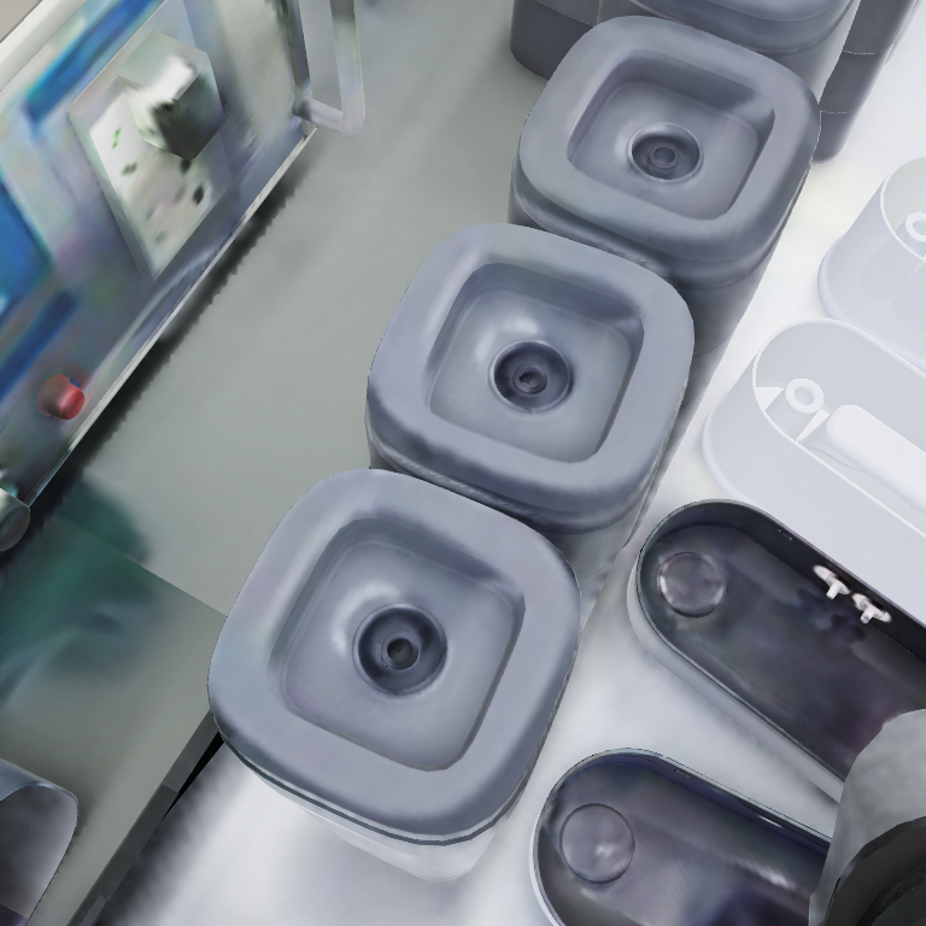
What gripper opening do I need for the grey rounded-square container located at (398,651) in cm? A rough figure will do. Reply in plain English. From the image, the width of the grey rounded-square container located at (398,651) is estimated at 8 centimeters.
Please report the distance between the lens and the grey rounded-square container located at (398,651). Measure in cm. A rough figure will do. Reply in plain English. From where the picture was taken, the grey rounded-square container located at (398,651) is about 25 centimeters away.
